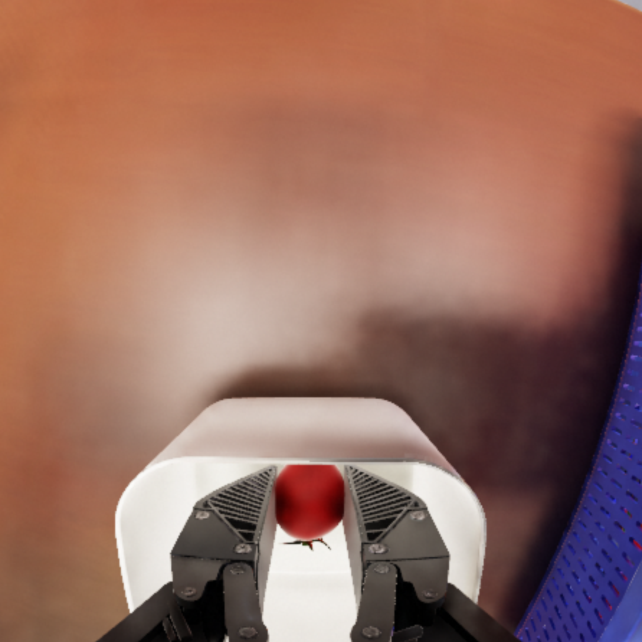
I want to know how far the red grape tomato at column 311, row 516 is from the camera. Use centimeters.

16.3 centimeters

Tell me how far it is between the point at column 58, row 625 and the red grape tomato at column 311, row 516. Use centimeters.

22.3 centimeters

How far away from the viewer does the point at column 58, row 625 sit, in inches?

8.8 inches

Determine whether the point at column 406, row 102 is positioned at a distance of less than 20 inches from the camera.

yes

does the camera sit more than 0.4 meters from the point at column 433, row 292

no

